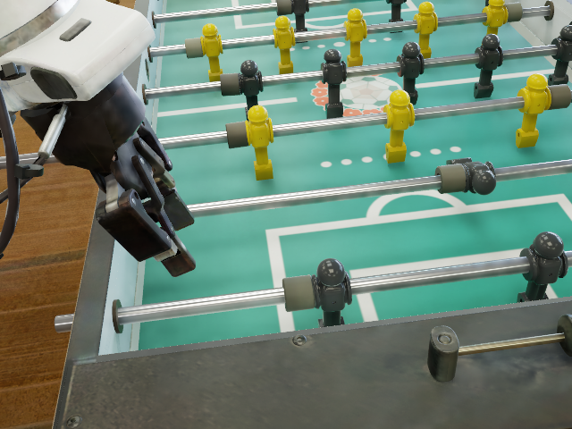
The camera is separated from the foosball rod at (252, 130) by 818mm.
Looking through the camera, the spot at pixel (333, 319) is about 624mm away.
The depth of the spot at pixel (46, 292) is 1825mm.
The depth of the spot at pixel (562, 155) exceeds that of the spot at pixel (518, 298) by 237mm.
The distance from the camera to the spot at pixel (223, 341) comes out to 515mm.
Between the spot at pixel (178, 214) and the spot at pixel (79, 189), the one closer to the camera is the spot at pixel (178, 214).
The Euclidean distance from the spot at pixel (178, 214) to the foosball rod at (252, 130) measures 281mm.
distance from the spot at pixel (562, 155) to the spot at pixel (223, 341) is roughly 600mm
